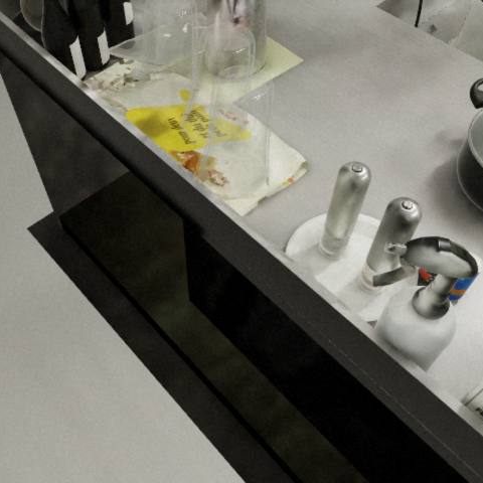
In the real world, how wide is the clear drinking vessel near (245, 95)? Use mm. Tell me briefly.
The clear drinking vessel near (245, 95) has a width of 115 millimetres.
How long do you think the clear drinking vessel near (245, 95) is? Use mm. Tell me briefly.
Tip to tip, the clear drinking vessel near (245, 95) measures about 248 millimetres.
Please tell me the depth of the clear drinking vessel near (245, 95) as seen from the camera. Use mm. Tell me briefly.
The clear drinking vessel near (245, 95) appears at a camera distance of 960 millimetres.
